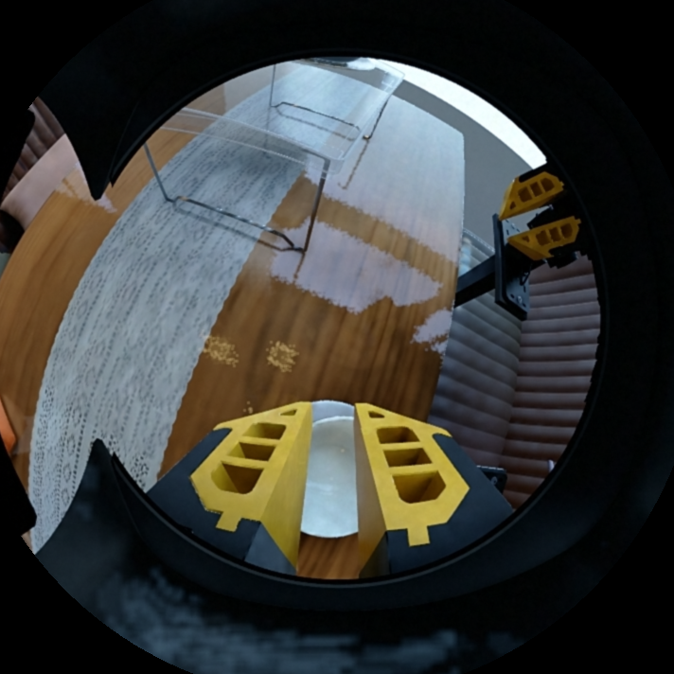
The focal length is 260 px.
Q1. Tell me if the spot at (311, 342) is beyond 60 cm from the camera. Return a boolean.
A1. false

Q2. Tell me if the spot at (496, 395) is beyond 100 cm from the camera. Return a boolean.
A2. false

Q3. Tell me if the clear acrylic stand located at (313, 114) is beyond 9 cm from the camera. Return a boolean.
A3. true

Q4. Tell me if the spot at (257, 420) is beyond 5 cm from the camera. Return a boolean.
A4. true

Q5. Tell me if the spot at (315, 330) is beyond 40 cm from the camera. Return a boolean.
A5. false

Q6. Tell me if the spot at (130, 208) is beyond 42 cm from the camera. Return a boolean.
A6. false

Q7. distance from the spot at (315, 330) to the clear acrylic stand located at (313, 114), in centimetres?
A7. about 20.9 cm

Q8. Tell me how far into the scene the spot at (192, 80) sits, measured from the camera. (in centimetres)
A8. about 0.8 cm

